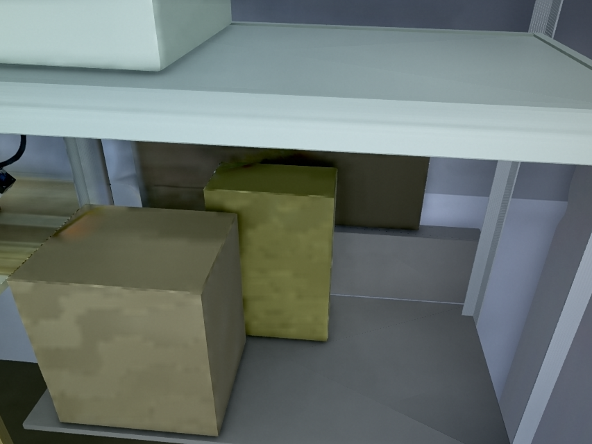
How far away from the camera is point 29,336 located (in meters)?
0.802

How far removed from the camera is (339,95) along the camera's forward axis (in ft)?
1.585

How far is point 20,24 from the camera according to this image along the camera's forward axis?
55.3 centimetres

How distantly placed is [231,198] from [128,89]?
44.0 centimetres

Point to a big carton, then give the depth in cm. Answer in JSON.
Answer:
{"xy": [149, 349], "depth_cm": 78.6}

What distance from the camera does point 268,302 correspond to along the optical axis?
104.8cm

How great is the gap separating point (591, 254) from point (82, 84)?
622mm

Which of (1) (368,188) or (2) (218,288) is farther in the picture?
(1) (368,188)

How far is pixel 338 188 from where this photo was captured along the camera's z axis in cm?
110.8

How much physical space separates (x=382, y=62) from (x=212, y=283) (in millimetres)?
419

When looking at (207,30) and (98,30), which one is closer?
(98,30)

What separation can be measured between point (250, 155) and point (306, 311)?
0.370m

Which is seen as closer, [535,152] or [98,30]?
[535,152]

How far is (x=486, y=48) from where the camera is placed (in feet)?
2.371

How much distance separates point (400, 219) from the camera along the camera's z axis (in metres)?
1.130

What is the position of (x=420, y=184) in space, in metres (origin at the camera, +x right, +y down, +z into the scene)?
(0.282, -0.085, 1.078)

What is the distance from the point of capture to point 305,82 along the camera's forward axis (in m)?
0.537

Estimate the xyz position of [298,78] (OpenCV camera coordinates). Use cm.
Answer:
(0.3, -16.4, 55.3)
